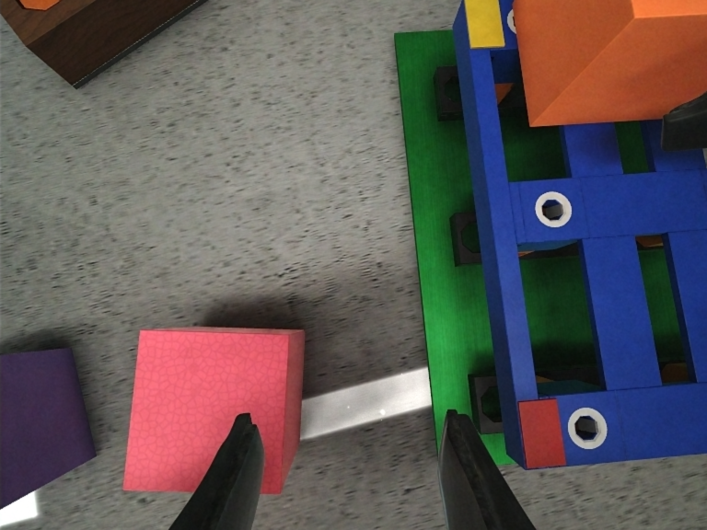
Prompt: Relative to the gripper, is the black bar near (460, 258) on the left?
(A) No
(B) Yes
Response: A

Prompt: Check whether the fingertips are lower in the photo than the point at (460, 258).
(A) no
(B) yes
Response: B

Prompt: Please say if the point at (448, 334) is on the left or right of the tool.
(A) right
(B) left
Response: A

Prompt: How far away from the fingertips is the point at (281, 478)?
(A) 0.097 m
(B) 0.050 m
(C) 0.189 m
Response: B

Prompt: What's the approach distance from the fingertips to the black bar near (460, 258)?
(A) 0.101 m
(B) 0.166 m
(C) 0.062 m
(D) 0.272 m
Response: A

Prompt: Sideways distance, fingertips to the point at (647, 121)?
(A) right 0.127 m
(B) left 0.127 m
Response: A

